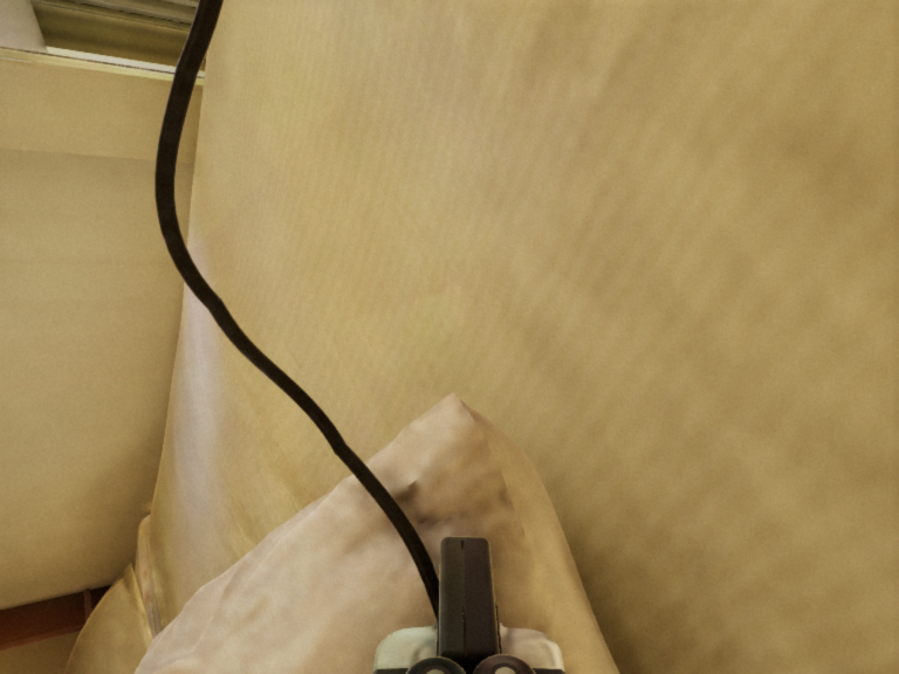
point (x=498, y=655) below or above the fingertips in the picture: Below.
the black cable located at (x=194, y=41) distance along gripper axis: 9 mm.
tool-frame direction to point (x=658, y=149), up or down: Up.
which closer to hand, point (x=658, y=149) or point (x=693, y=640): Point (x=693, y=640).
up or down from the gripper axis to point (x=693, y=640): Down.
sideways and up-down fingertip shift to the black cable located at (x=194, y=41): Left: 54 mm and up: 119 mm.
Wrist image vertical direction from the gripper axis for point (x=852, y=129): Up.
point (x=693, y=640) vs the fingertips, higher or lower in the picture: Lower.
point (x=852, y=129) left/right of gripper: Right.
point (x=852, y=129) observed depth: 141 mm.
